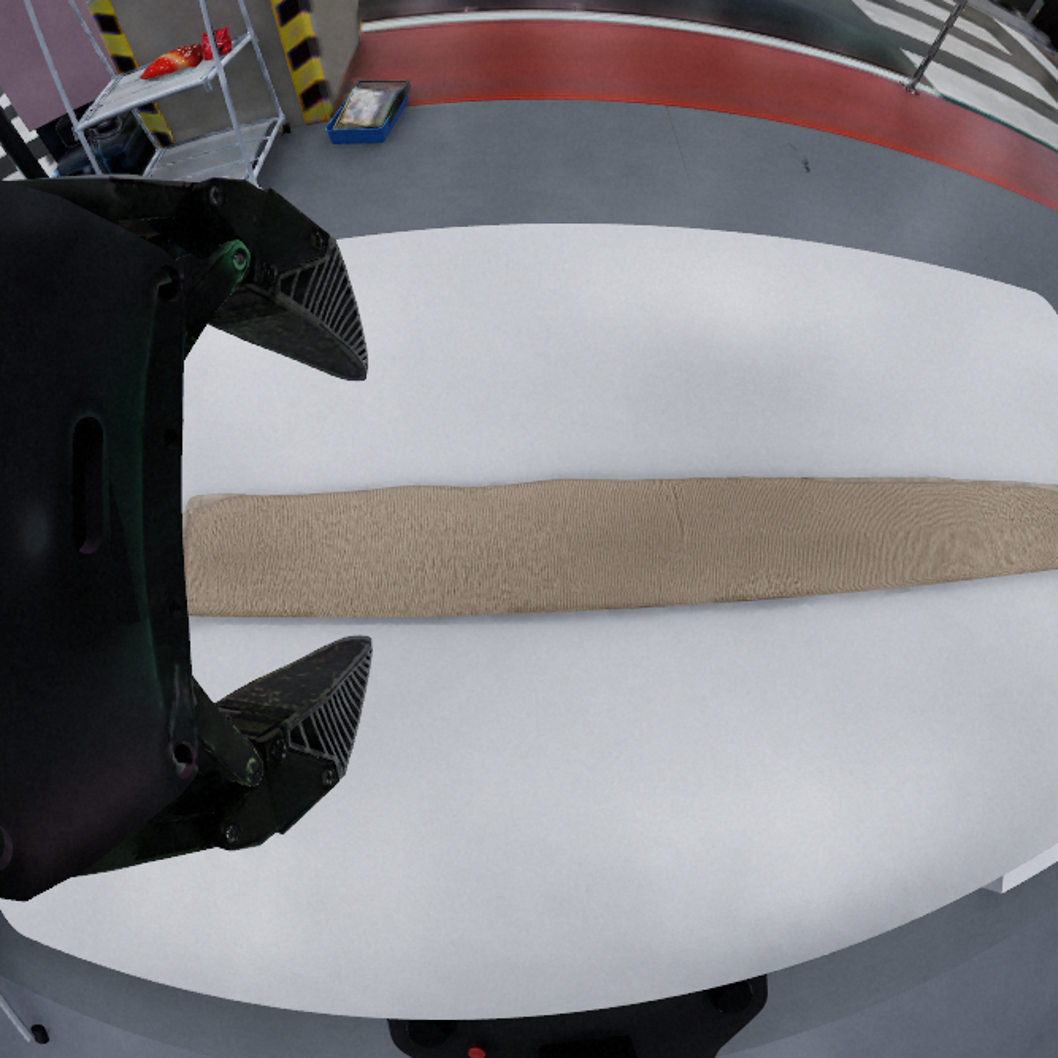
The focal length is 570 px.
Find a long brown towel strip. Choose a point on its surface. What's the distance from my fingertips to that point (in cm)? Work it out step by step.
Where the fingertips would meet: pixel (375, 507), depth: about 19.6 cm
Long brown towel strip: pixel (684, 554), depth: about 35.7 cm
Ahead = object depth - fingertip depth = 35.7 - 19.6 = 16.1 cm
Right of the fingertips: about 13.7 cm
Down from the fingertips: about 2.4 cm
Straight-line distance = sqrt(ahead^2 + right^2 + down^2) = sqrt(16.1^2 + 13.7^2 + 2.4^2) = 21.3 cm
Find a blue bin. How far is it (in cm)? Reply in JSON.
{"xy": [375, 103], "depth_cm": 139.9}
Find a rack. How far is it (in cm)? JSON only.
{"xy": [126, 99], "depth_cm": 91.1}
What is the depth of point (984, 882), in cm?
33.2
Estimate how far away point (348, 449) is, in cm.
36.5
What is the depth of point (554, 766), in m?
0.329
